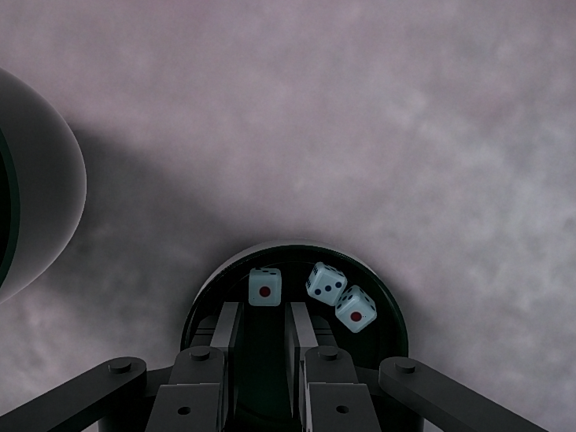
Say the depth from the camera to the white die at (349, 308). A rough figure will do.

roughly 15 centimeters

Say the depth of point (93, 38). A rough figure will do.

roughly 15 centimeters

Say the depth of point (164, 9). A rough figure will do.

roughly 15 centimeters

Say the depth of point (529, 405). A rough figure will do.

roughly 18 centimeters

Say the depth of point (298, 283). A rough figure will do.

roughly 16 centimeters

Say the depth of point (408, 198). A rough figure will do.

roughly 16 centimeters

